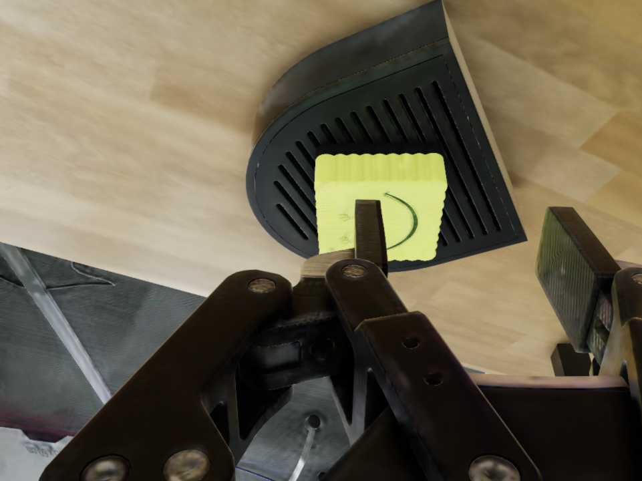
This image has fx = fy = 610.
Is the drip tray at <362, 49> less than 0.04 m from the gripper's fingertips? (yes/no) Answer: No
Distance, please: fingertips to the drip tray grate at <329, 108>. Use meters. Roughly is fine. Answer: About 0.08 m
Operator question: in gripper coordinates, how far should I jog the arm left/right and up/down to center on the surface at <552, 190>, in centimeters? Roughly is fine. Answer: 7 cm right and 4 cm down
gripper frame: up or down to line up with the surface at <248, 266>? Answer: Down
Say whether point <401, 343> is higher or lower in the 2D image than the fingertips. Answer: Lower
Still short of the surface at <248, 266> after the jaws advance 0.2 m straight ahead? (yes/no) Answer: No
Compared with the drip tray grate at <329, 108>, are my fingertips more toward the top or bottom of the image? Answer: Bottom
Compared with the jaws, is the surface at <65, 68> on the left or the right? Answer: Left
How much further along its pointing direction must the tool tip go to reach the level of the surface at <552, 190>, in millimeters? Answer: About 132 mm
